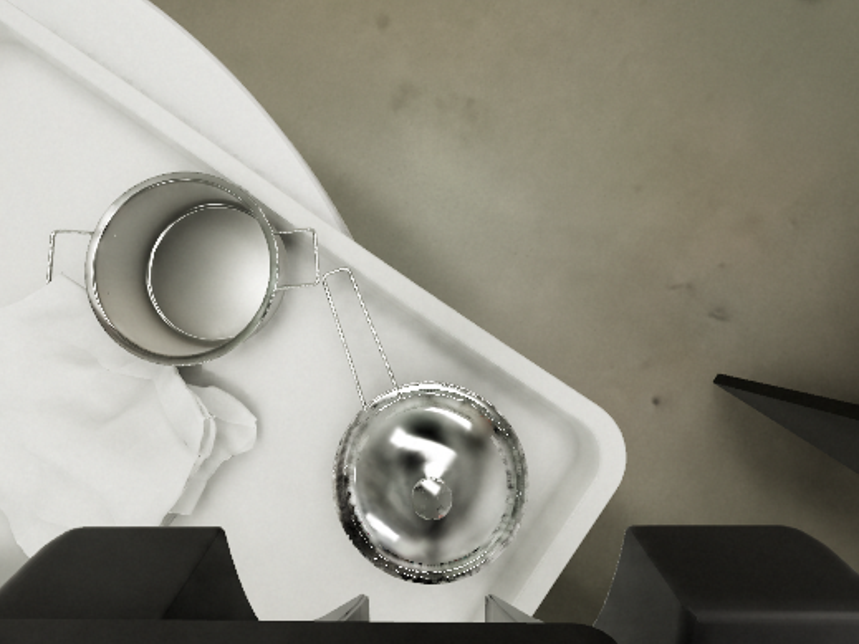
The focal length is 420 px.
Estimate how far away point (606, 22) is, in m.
1.019
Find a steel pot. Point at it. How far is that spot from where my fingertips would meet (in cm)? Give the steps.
Where the fingertips would meet: pixel (426, 606), depth ≈ 13.3 cm
Steel pot: pixel (191, 255), depth ≈ 25.0 cm
Ahead = object depth - fingertip depth = 25.0 - 13.3 = 11.7 cm
Right of the fingertips ≈ -13.5 cm
Down from the fingertips ≈ -11.7 cm
Distance = √(ahead² + right² + down²) = √(11.7² + (-13.5)² + (-11.7)²) = 21.4 cm
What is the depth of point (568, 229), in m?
0.988
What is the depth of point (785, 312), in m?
0.971
